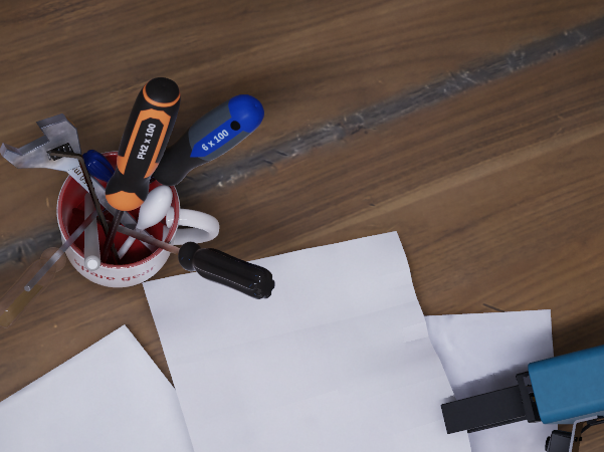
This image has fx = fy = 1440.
Query: What's the straight distance from the grey marker at pixel column 91, row 246 over to pixel column 599, row 36 (feet)? Reply in plain English.
Result: About 1.7 feet.
Query: Pixel column 427, row 111 is how far from the camera (feet)? Reply in plain English.
Result: Around 4.1 feet.
Query: Range to the grey marker at pixel column 91, row 246 (feet)? Reply in plain English.
Result: I'd estimate 3.6 feet.
Query: What is the distance between the white utensil at pixel column 158, row 211 and the black screwdriver at pixel column 192, row 258, measured point to point (feet)? Reply in plain English.
Result: That's roughly 0.2 feet.
Query: For this image, determine the depth of the black screwdriver at pixel column 192, row 258. Report lengths in feet. Reply in plain English.
Result: 3.5 feet from the camera.
Query: How far does the camera sit from pixel column 166, row 406 (feet)? Reply in plain English.
Result: It's about 3.8 feet away.
